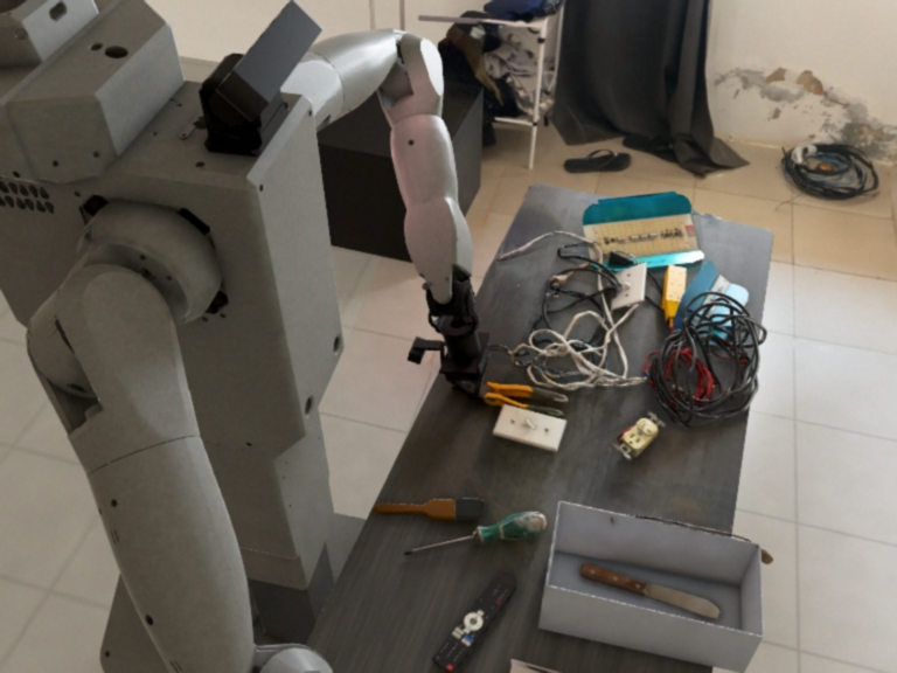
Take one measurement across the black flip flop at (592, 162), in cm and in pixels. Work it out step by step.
Real size ≈ 27.2 cm
Edge pixels: (562, 164), (631, 160)
Size in the image = √((631 − 562)² + (164 − 160)²) = 69 px
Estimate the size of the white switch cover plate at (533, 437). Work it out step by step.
Real size ≈ 11.4 cm
Edge pixels: (497, 418), (561, 436)
Size in the image = √((561 − 497)² + (436 − 418)²) = 66 px
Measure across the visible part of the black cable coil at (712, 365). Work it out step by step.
Real size ≈ 18.5 cm
Edge pixels: (666, 338), (757, 391)
Size in the image = √((757 − 666)² + (391 − 338)²) = 105 px
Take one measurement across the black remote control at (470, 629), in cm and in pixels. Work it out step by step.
Real size ≈ 17.7 cm
Edge pixels: (442, 668), (512, 573)
Size in the image = √((512 − 442)² + (668 − 573)²) = 118 px
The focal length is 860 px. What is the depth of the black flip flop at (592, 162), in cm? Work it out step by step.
Distance from the camera = focal length × real size / size in the image = 860 × 27.2 / 69 = 339.0 cm
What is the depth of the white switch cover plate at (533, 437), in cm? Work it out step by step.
Distance from the camera = focal length × real size / size in the image = 860 × 11.4 / 66 = 148.5 cm
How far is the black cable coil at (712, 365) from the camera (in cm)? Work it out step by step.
Distance from the camera = focal length × real size / size in the image = 860 × 18.5 / 105 = 151.5 cm
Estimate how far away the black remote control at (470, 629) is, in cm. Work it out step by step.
Distance from the camera = focal length × real size / size in the image = 860 × 17.7 / 118 = 129.0 cm
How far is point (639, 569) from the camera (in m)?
1.311
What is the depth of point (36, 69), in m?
0.855
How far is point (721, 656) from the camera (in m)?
1.182
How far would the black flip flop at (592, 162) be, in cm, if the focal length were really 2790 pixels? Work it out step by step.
Distance from the camera = focal length × real size / size in the image = 2790 × 27.2 / 69 = 1099.8 cm
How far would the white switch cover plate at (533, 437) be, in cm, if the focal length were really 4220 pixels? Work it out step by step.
Distance from the camera = focal length × real size / size in the image = 4220 × 11.4 / 66 = 728.9 cm
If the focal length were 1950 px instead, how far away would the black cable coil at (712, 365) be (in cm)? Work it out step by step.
Distance from the camera = focal length × real size / size in the image = 1950 × 18.5 / 105 = 343.6 cm
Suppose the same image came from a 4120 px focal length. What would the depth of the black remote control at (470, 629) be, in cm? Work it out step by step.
Distance from the camera = focal length × real size / size in the image = 4120 × 17.7 / 118 = 618.0 cm
